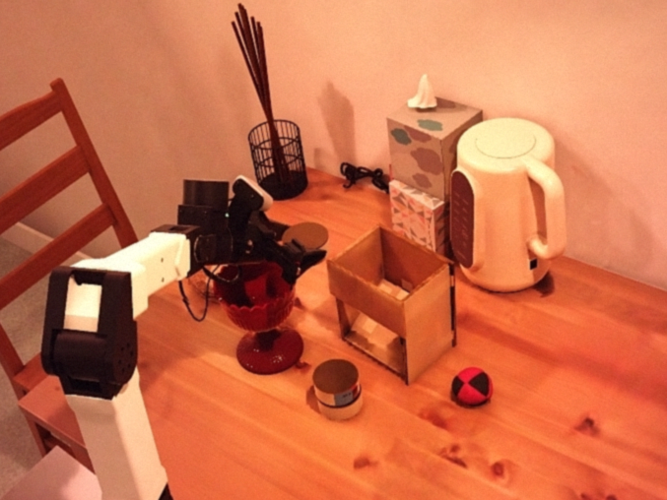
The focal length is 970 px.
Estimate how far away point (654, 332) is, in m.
1.49
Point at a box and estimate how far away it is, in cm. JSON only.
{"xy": [396, 299], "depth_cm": 137.1}
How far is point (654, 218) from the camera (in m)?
1.49
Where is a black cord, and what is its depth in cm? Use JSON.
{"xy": [368, 172], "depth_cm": 183.4}
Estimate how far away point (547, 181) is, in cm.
139.8
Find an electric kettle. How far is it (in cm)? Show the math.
Pixel: (523, 182)
Edge pixels: (508, 118), (508, 293)
Apparent size = 293 - 118 = 175 px
True size ≈ 28.1 cm
Depth = focal length × true size / apparent size = 970 × 28.1 / 175 = 155.8 cm
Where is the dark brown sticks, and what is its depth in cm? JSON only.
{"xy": [249, 45], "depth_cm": 171.7}
